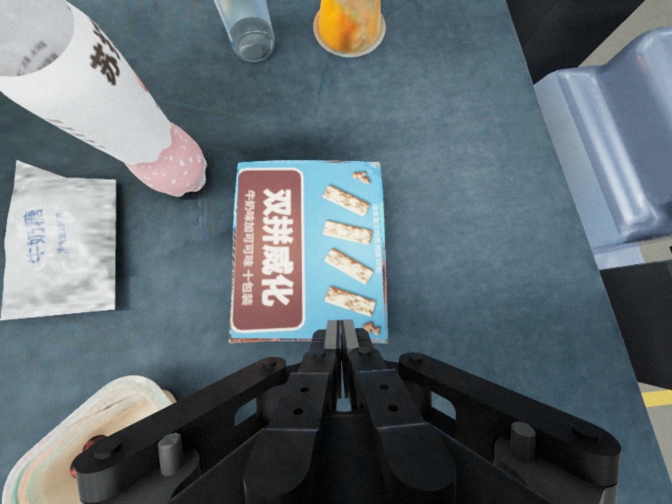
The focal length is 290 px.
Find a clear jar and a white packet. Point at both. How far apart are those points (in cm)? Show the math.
Clear jar: at (260, 44), depth ≈ 32.5 cm
White packet: at (38, 250), depth ≈ 26.7 cm
Gap in the image plane ≈ 30.3 cm
Depth gap = 32.5 − 26.7 = 5.8 cm
Straight-line distance = √(gap in the image plane² + depth gap²) = √(30.3² + 5.8²) = 30.9 cm
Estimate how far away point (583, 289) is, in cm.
29.7
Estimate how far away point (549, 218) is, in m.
0.312
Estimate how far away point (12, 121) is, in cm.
33.2
